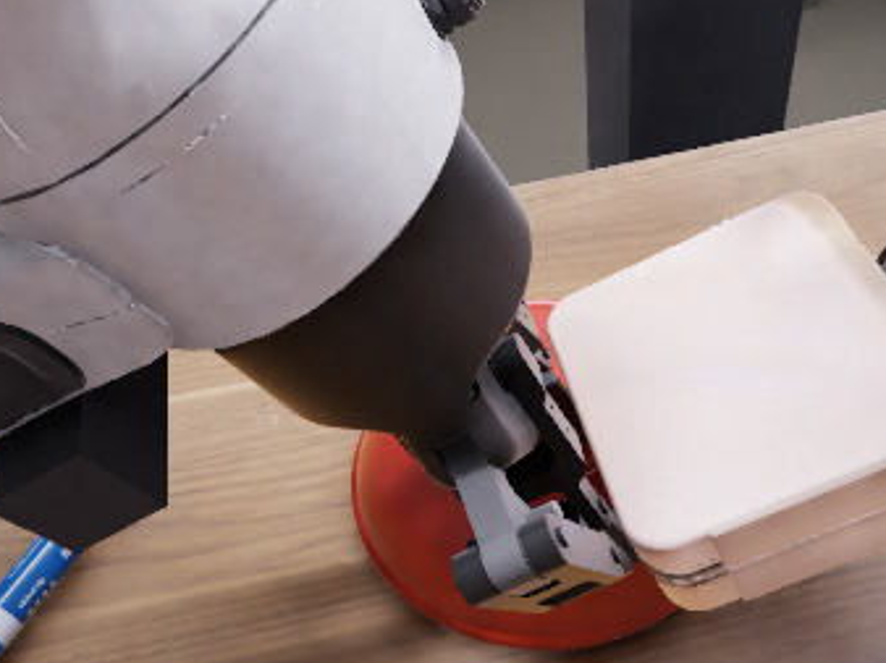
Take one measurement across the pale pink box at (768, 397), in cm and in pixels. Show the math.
Real size ≈ 10.7 cm
Opposite edges: (694, 238), (845, 563)
Size in the image = √((845 − 694)² + (563 − 238)²) = 358 px
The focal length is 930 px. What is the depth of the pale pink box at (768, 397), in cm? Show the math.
Distance from the camera = focal length × real size ÷ size in the image = 930 × 10.7 ÷ 358 = 27.8 cm
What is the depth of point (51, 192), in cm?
13.9
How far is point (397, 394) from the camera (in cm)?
19.5
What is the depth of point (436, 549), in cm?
34.7
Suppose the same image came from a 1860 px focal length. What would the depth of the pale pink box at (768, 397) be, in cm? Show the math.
Distance from the camera = focal length × real size ÷ size in the image = 1860 × 10.7 ÷ 358 = 55.6 cm
